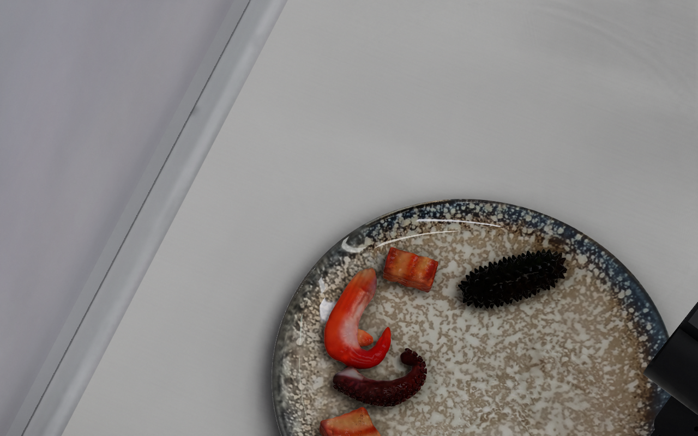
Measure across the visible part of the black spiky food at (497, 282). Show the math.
True size ≈ 7.4 cm
Edges: (461, 293), (563, 264)
Apparent size = √((563 − 461)² + (293 − 264)²) = 106 px
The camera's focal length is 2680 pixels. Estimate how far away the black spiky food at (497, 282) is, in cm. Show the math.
Depth = focal length × true size ÷ apparent size = 2680 × 7.4 ÷ 106 = 187.1 cm
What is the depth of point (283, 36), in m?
1.972
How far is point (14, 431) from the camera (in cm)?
183.4
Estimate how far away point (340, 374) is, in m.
1.816
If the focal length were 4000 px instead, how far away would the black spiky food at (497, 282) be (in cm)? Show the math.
Depth = focal length × true size ÷ apparent size = 4000 × 7.4 ÷ 106 = 279.2 cm
